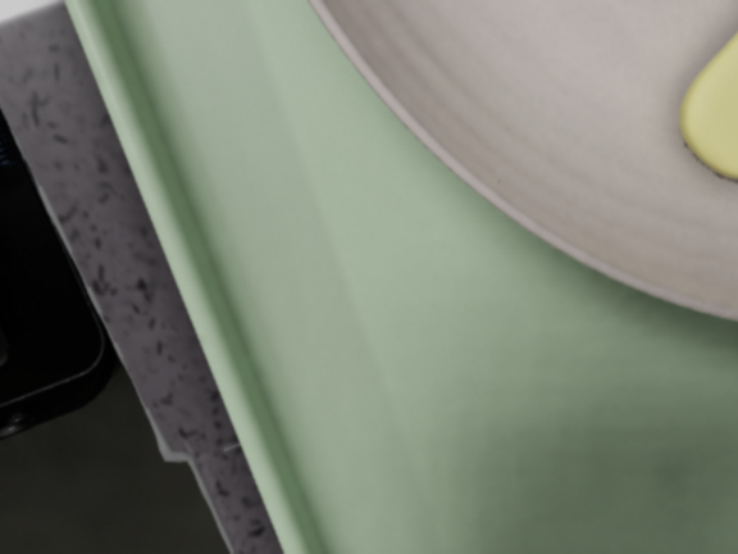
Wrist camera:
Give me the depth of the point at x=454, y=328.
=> 19.3 cm
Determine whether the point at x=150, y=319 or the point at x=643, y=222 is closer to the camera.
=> the point at x=643, y=222
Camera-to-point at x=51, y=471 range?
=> 105.2 cm
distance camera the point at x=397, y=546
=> 19.9 cm
